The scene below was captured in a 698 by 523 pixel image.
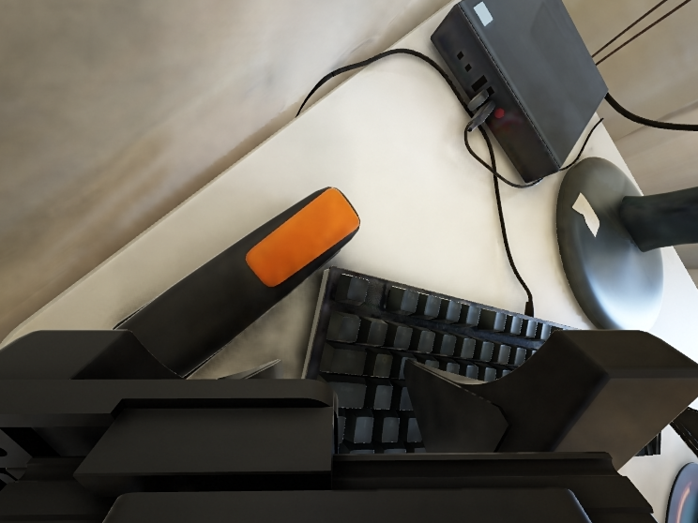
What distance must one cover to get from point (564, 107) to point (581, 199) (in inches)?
4.18

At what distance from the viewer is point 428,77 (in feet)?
0.792

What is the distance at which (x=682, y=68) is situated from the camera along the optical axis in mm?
600

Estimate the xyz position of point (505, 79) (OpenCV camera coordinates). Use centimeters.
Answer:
(14.5, -16.9, 23.2)

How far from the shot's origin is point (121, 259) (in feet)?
0.446

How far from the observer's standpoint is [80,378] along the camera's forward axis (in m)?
0.039

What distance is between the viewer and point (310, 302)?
0.174 m

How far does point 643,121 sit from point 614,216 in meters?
0.112

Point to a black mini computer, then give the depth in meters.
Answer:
[535, 118], 0.244 meters

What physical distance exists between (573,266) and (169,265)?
0.388 m

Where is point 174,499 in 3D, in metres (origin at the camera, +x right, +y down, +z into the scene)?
(-0.018, 0.024, 0.025)

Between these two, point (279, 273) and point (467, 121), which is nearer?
point (279, 273)

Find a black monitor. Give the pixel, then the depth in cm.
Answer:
[601,229], 31.2 cm

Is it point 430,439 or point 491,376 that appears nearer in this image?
point 430,439

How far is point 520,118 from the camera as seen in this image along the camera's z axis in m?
0.240

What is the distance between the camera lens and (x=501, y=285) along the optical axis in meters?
0.253

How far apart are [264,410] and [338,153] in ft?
0.628

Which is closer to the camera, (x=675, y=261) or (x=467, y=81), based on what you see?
(x=467, y=81)

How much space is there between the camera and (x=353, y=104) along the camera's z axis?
205 millimetres
